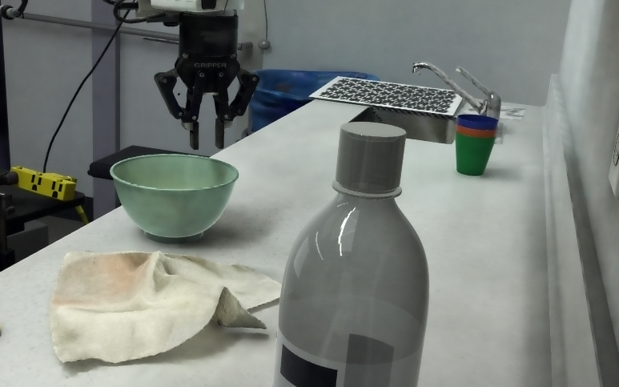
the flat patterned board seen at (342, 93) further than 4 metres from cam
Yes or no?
no
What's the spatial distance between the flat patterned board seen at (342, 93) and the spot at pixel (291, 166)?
The distance is about 0.780 metres.
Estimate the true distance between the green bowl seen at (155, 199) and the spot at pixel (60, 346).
Estimated: 0.253 metres.
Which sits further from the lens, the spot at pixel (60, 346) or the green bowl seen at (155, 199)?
The green bowl seen at (155, 199), it's more distant.
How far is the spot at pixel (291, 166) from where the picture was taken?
Its depth is about 1.354 metres.
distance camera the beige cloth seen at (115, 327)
I'd estimate 0.708 metres.
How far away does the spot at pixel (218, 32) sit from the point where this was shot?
About 0.892 metres from the camera.
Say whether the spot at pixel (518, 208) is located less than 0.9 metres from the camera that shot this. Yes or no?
no
